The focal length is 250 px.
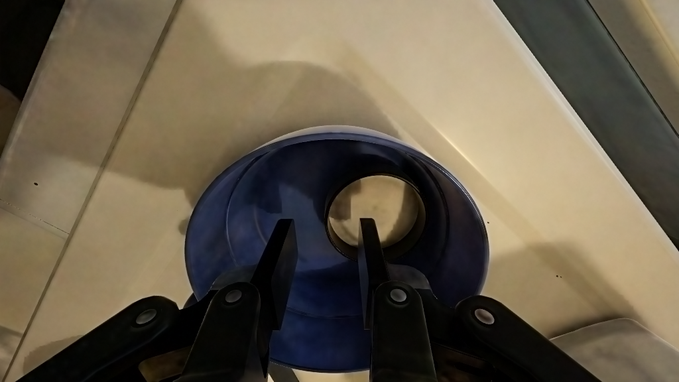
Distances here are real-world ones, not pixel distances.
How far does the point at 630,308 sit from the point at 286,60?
10.23 inches

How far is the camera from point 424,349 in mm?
50

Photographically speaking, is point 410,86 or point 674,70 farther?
point 674,70

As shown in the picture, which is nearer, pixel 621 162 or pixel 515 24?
pixel 515 24

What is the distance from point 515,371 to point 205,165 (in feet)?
0.435

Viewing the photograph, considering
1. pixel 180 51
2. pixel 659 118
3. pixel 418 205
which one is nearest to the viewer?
pixel 180 51

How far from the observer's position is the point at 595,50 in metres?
0.206

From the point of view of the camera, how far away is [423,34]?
98 millimetres

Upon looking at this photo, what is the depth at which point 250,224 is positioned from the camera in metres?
0.131

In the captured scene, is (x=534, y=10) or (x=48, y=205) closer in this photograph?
(x=48, y=205)

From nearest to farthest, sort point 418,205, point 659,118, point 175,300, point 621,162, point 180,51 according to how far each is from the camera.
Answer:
point 180,51 < point 418,205 < point 175,300 < point 659,118 < point 621,162

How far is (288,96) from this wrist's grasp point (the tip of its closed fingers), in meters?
0.064

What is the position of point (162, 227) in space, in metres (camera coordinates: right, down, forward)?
(-0.098, 0.020, 0.136)

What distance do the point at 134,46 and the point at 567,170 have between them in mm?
202

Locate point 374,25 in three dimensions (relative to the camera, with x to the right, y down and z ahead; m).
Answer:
(0.014, -0.065, 0.096)

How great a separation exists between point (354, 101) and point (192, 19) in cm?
7.0

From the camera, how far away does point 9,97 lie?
3.529 ft

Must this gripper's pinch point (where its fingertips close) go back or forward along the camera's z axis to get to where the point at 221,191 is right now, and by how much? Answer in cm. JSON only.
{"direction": "back", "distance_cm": 1.9}

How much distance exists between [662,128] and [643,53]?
9.4cm

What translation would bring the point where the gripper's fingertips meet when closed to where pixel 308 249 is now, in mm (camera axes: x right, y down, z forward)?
(-12, 13, 32)

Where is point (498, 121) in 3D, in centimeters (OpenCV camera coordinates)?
(7.2, -3.2, 11.2)

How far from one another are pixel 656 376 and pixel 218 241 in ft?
0.790

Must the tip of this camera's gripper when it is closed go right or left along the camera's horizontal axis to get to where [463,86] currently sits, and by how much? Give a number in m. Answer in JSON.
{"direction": "right", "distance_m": 0.059}

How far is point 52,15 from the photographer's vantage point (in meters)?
0.947

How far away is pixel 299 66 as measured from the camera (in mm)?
104

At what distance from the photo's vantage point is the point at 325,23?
0.096 m

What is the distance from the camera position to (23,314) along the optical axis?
16.6 centimetres
